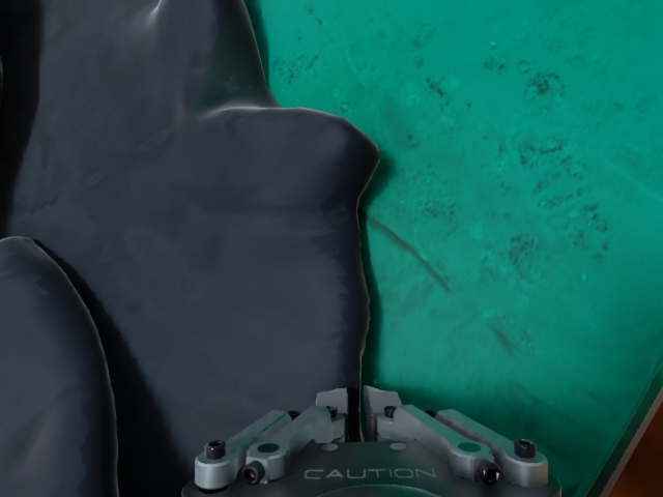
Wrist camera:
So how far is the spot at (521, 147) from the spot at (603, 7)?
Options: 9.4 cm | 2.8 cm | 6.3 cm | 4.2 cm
9.4 cm
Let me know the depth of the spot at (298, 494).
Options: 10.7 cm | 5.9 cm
10.7 cm
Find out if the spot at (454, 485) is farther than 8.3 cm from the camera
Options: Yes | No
Yes
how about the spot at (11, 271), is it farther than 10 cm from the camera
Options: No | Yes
Yes
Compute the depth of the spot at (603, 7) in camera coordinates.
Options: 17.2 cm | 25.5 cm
25.5 cm
